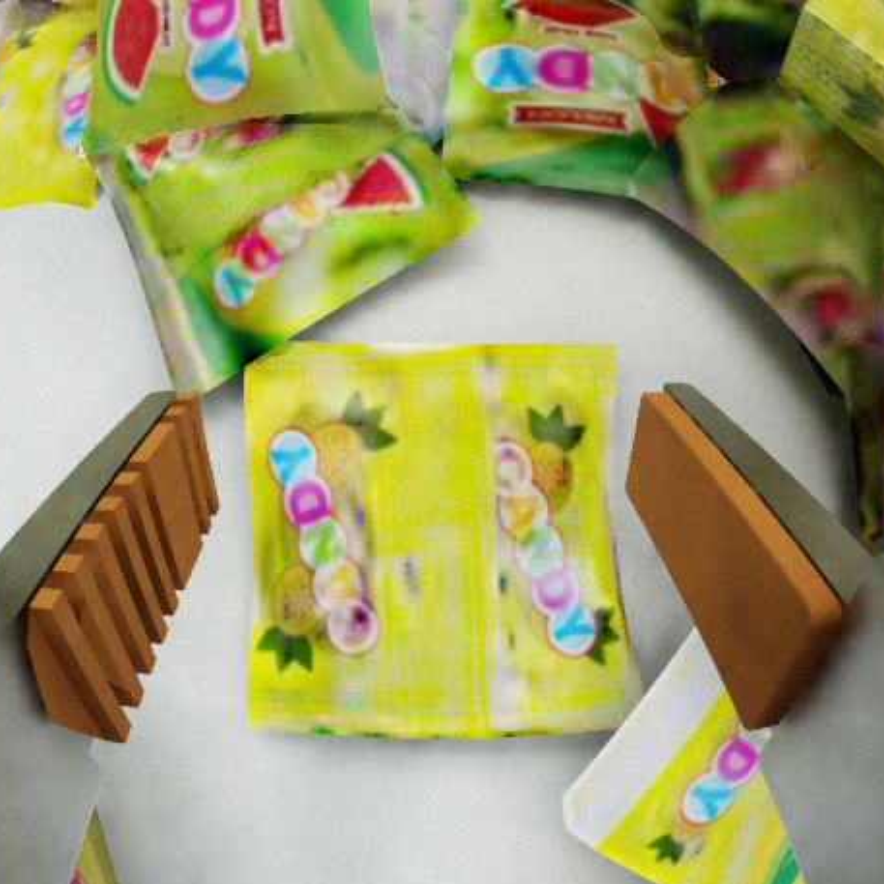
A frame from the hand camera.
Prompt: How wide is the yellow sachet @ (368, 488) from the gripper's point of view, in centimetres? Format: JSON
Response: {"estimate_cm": 5.6}

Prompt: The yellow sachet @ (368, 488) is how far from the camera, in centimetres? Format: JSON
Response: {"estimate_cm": 8.5}

